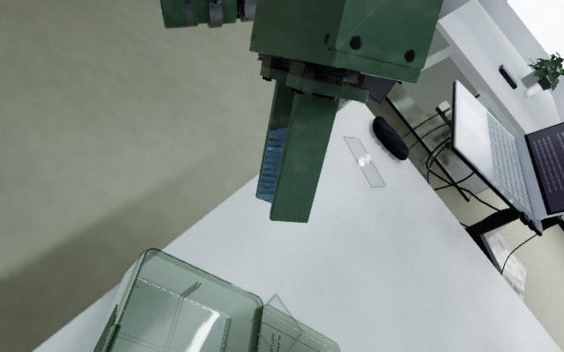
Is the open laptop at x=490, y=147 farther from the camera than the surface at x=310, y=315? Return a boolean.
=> true
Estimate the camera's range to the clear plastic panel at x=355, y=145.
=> 72.7 centimeters
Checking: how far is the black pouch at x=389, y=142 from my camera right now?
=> 79.2 centimeters
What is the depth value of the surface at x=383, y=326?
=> 52.9 centimeters
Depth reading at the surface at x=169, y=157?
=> 142.7 centimeters
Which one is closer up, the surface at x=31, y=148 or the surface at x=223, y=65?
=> the surface at x=31, y=148
